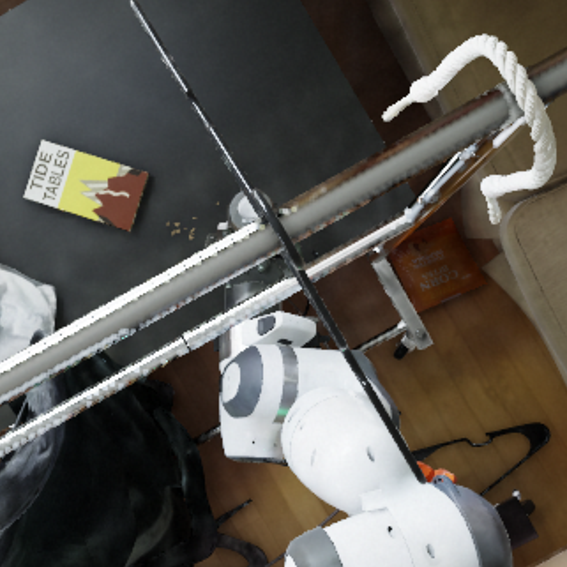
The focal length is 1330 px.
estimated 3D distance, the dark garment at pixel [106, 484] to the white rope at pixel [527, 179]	3.9 feet
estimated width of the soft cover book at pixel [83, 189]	0.3 feet
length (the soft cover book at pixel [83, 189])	0.6 feet
